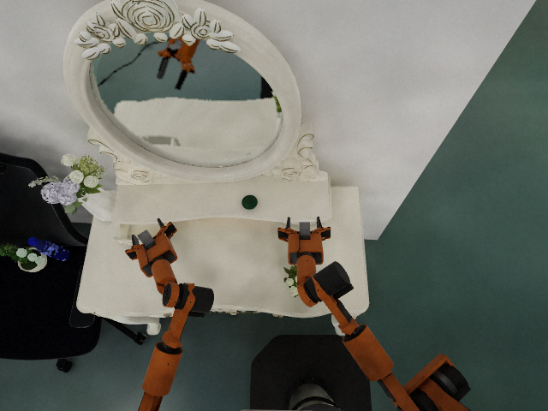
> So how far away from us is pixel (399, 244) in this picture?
approximately 2.10 m
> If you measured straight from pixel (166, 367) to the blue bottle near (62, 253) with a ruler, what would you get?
approximately 1.13 m
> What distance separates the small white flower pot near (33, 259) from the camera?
approximately 1.61 m
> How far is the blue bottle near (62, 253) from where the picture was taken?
approximately 1.67 m
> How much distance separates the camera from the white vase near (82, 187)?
approximately 1.15 m
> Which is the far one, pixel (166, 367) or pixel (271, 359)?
pixel (271, 359)
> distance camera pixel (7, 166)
approximately 1.26 m
